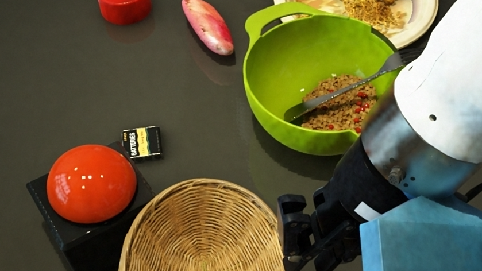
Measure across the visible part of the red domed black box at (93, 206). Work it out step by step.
Real size ≈ 10.4 cm
Opposite edges: (50, 231), (144, 179)
Size in pixels = sqrt((144 - 50)^2 + (231 - 179)^2) = 107 px
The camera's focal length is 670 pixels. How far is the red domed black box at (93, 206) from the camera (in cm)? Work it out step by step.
Distance = focal length * real size / size in pixels = 670 * 10.4 / 107 = 65.1 cm
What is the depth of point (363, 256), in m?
0.45
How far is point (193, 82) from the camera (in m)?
0.86
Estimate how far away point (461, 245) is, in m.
0.47
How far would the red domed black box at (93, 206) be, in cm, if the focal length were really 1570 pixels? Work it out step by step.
Distance = focal length * real size / size in pixels = 1570 * 10.4 / 107 = 152.6 cm
